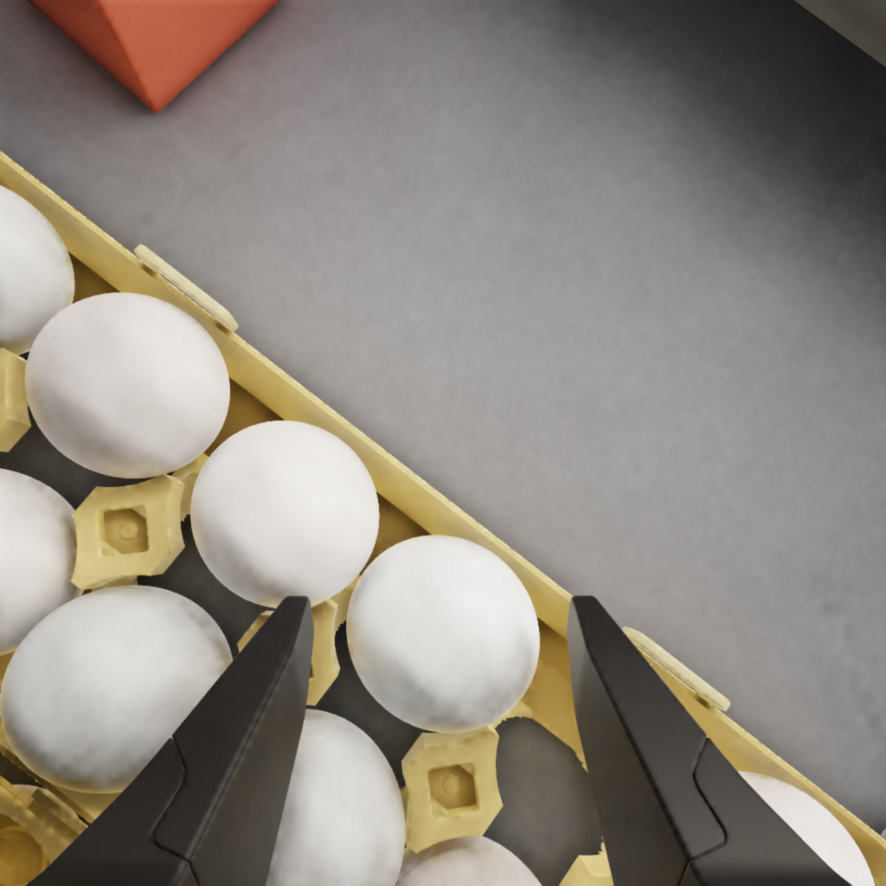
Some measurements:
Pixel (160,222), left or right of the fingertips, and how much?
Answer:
7.5cm to the left.
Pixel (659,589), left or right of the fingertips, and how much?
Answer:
5.8cm to the right.
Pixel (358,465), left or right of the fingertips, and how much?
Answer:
1.7cm to the left.
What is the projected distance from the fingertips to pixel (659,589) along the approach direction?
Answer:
4.4cm.
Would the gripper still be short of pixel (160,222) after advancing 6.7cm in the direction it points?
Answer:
Yep.
